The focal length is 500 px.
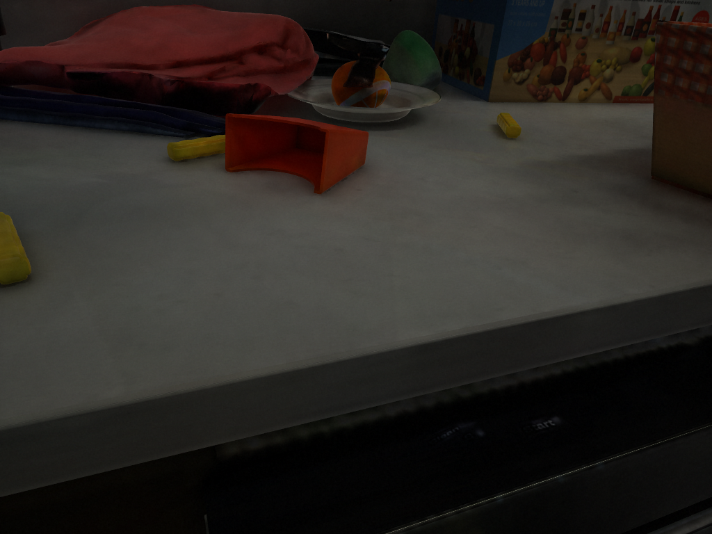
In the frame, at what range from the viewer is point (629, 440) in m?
0.219

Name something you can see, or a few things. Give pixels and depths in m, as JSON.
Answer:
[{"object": "small yellow bar", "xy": [206, 145], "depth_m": 0.339}, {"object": "dark blue cloth", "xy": [45, 103], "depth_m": 0.397}]

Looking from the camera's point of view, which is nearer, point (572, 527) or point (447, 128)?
point (572, 527)

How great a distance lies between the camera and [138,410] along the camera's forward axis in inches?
5.73

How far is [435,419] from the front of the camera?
0.730 ft

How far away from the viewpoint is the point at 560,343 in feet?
0.671

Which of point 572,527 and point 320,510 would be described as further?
point 572,527

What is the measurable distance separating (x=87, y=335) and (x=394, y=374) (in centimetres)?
10.6

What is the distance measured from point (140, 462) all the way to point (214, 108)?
33.7 cm

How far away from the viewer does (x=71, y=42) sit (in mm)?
517

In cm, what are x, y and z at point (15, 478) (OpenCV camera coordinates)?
(-9.7, 6.0, 14.2)

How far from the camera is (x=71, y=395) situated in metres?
0.144

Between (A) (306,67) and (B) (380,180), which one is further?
(A) (306,67)

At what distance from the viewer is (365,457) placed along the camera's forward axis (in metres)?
0.202

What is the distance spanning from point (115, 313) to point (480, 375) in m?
0.139

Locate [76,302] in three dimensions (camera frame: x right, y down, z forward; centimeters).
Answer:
(-10.4, 1.3, 18.5)

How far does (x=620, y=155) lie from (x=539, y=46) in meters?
0.220

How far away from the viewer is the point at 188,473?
18.5 centimetres
